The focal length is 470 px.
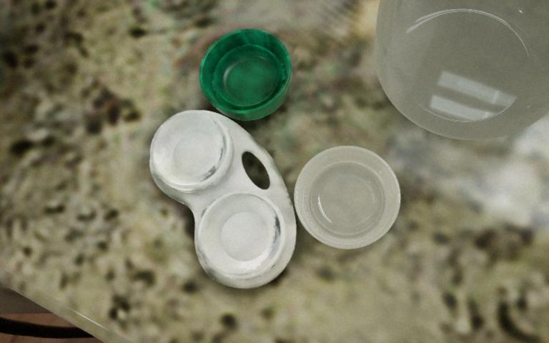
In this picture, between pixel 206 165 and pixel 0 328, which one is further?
pixel 0 328

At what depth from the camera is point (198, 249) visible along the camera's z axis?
14.7 cm

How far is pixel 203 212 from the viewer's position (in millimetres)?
150

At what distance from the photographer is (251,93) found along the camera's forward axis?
16.5cm

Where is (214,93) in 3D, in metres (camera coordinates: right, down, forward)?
(-0.021, -0.027, 0.167)

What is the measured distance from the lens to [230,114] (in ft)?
0.519

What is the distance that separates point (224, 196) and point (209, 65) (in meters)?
0.050

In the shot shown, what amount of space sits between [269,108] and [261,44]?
2.7cm

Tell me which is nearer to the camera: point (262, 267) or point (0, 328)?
point (262, 267)

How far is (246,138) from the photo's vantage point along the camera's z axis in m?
0.155

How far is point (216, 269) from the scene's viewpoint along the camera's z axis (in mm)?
139

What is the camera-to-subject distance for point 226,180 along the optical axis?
0.499 ft

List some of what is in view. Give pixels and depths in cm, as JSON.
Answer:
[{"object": "black cord", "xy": [8, 329], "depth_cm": 20.3}]

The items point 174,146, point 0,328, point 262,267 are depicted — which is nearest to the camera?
point 262,267

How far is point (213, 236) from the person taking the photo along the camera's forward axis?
0.146 metres

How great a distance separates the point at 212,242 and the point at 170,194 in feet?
0.073

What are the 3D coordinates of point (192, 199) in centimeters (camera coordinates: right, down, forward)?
(-2.6, 0.9, 15.2)
